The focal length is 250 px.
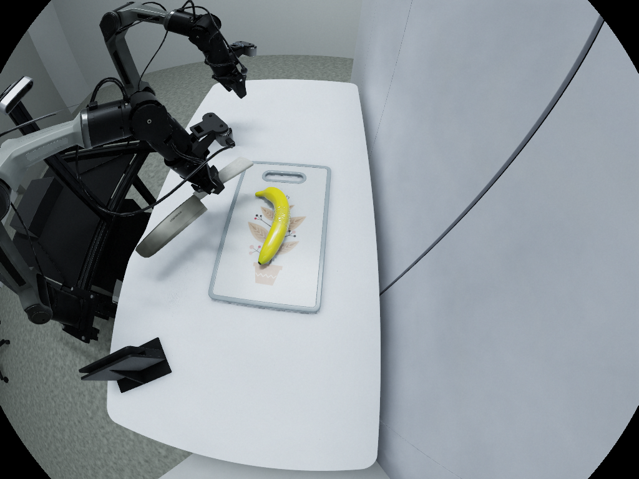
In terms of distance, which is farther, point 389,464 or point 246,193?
point 246,193

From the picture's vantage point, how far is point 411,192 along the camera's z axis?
1.336 ft

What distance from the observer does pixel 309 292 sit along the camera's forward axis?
0.474 metres

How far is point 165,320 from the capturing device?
0.434 meters

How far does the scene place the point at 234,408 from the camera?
1.218 feet

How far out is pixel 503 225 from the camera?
0.587 ft

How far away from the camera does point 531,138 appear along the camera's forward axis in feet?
0.443

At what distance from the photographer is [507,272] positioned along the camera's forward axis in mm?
170

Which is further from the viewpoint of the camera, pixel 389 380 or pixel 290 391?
pixel 389 380

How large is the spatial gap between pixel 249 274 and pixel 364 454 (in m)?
0.433

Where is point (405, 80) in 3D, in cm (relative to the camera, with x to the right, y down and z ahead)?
(17.4, -32.0, 40.6)

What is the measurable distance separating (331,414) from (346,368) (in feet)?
0.315

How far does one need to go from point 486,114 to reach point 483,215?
105mm

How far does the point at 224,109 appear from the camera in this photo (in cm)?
74.6

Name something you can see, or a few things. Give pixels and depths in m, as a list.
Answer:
- yellow banana (273, 195): 0.527 m
- black knife stand (139, 360): 0.324 m

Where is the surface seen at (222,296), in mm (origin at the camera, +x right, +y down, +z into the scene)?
(-192, 113, 458)

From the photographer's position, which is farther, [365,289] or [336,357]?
[365,289]

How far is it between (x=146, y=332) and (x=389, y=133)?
715 mm
